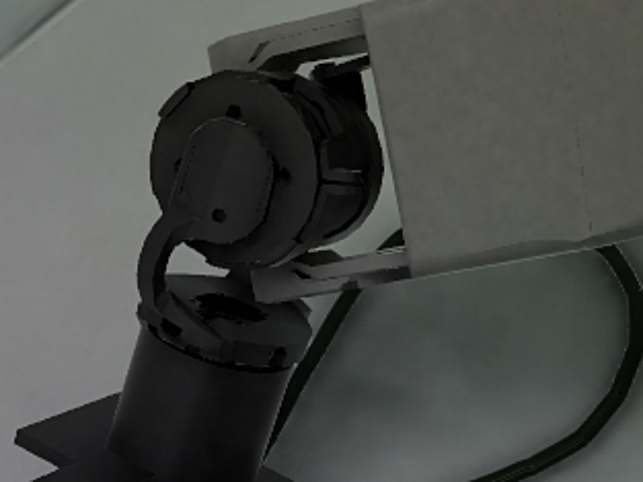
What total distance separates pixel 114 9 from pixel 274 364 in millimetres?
321

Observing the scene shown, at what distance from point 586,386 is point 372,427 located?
97 millimetres

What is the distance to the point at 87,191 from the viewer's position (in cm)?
63.1

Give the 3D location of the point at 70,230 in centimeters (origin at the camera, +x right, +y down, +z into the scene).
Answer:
(-12.4, -0.5, 62.1)

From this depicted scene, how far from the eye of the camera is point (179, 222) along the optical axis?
0.405m

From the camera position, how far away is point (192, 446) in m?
0.430

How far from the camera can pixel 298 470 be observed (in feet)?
1.787

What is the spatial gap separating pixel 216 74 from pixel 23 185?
0.259m

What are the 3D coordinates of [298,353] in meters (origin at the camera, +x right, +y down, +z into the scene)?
(-0.008, 0.040, 0.436)

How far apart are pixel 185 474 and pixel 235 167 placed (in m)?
0.113

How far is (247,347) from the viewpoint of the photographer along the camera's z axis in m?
0.419

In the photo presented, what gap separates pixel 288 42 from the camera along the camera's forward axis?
413mm

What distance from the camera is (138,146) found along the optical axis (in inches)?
25.16

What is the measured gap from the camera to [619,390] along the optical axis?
52.5cm

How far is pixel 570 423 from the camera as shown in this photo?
53.6 cm

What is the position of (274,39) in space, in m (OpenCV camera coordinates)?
(-0.016, -0.067, 0.415)

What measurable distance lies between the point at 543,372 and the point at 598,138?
0.195 metres
